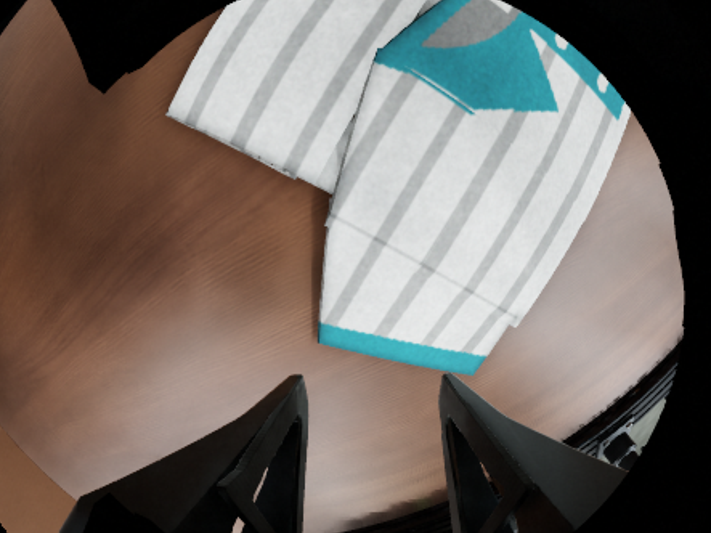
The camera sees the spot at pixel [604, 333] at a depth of 7.1 in.
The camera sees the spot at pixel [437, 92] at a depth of 4.5 in.
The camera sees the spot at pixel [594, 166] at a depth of 5.0 in.
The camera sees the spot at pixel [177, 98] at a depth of 4.3 in.
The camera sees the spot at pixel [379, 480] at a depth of 8.5 in.
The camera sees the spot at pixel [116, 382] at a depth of 6.6 in.
